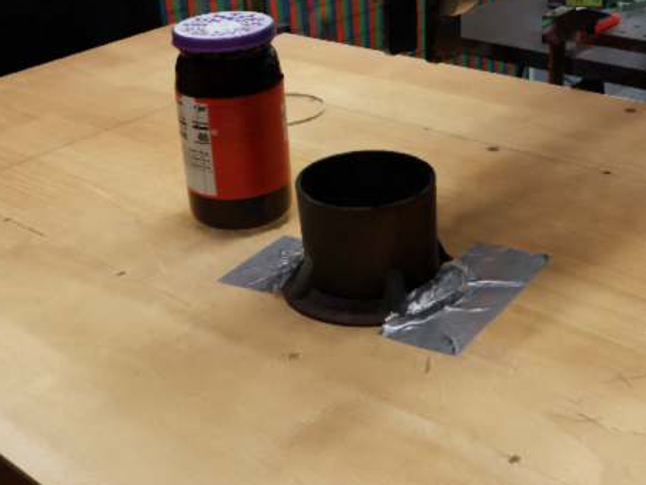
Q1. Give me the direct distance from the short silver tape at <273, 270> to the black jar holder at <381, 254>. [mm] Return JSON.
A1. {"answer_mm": 95}

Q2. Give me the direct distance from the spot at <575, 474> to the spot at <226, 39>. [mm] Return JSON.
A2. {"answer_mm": 333}

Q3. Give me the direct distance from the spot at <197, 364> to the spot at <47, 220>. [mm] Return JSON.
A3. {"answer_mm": 235}

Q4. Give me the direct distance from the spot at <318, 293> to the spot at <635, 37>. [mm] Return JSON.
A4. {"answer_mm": 574}

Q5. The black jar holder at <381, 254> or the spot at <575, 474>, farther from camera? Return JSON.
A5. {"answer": "black jar holder at <381, 254>"}

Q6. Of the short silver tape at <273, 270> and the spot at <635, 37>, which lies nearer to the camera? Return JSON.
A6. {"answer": "short silver tape at <273, 270>"}

